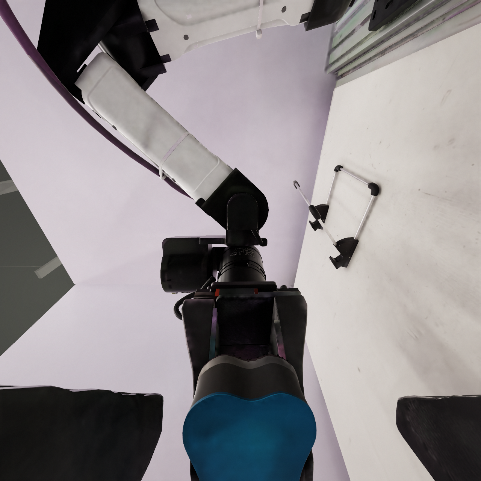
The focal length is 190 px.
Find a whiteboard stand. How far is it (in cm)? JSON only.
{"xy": [350, 244], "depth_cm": 36.3}
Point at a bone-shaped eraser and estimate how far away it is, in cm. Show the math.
Pixel: (240, 417)
Endpoints: (186, 417), (314, 417)
Apparent size = 314 - 186 = 128 px
Real size ≈ 3.8 cm
Depth = focal length * real size / apparent size = 190 * 3.8 / 128 = 5.6 cm
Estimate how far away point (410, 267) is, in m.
0.251
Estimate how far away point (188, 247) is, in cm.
22.1
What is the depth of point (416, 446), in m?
0.057
